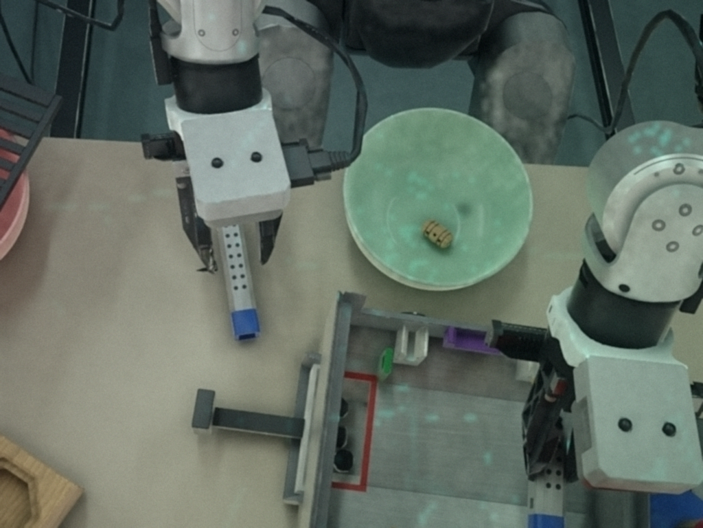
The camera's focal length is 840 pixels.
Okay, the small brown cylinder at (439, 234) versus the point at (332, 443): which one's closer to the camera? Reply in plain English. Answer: That would be the point at (332, 443).
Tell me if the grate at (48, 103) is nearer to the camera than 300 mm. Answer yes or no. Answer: No
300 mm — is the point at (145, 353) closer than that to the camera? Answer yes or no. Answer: No
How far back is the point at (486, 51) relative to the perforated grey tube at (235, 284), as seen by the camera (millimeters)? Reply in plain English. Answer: Close to 249 mm.
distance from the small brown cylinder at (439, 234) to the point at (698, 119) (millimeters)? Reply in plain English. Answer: They're about 1212 mm apart.
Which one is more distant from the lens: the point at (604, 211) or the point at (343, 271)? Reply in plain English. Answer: The farther one is the point at (343, 271).
